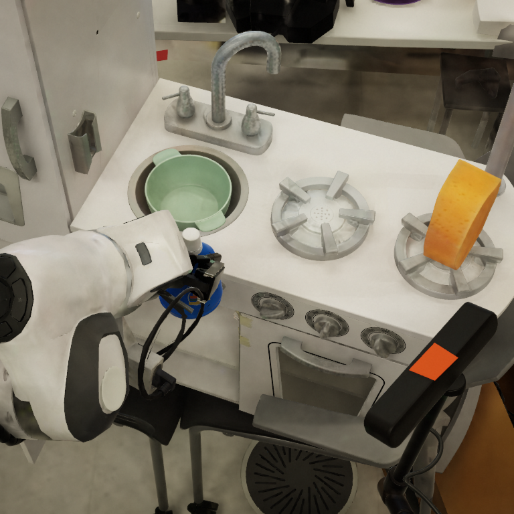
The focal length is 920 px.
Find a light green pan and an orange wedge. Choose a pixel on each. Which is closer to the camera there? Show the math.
Light green pan: pixel (200, 177), depth ≈ 131.1 cm
Orange wedge: pixel (454, 239), depth ≈ 108.4 cm
Comparison: 108.4 < 131.1
Closer to the camera: orange wedge
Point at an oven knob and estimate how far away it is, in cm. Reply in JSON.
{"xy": [326, 322], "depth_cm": 118.2}
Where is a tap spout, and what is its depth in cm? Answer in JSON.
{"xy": [263, 37], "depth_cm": 121.1}
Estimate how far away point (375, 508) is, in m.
1.930
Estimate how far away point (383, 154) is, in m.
1.305
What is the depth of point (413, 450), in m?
0.973
